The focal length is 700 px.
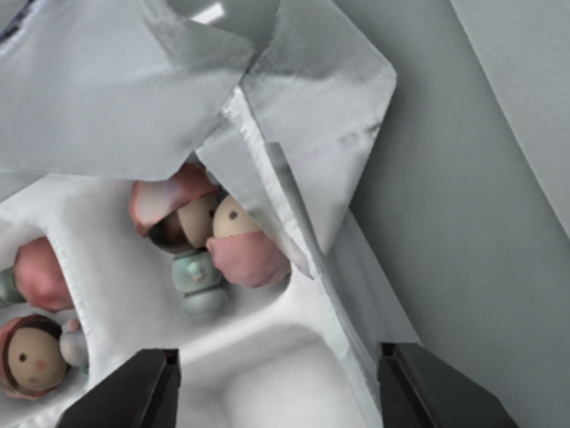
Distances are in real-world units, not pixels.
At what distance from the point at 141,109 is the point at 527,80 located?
0.072 meters

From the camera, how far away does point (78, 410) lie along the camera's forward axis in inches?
2.66

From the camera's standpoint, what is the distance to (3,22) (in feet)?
0.596

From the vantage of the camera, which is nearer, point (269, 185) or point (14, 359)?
point (269, 185)

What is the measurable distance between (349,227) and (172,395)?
59 millimetres

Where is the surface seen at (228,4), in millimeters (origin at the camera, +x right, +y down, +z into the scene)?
(-13, -47, 157)

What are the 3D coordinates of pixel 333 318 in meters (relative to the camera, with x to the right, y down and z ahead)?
(0.008, 0.017, 0.116)

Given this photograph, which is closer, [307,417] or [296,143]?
[296,143]

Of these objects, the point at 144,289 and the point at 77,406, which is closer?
the point at 77,406

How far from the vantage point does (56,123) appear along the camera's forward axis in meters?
0.131

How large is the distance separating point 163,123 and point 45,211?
0.110 feet

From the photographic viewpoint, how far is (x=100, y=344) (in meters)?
0.134

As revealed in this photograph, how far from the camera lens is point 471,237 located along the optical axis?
0.136 metres

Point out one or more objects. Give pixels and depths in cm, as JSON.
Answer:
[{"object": "figurine", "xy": [45, 344], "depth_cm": 15.6}]

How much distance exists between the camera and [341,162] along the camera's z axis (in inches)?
4.89

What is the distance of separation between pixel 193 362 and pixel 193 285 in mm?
20

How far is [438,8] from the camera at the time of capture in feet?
0.459

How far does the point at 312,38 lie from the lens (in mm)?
129
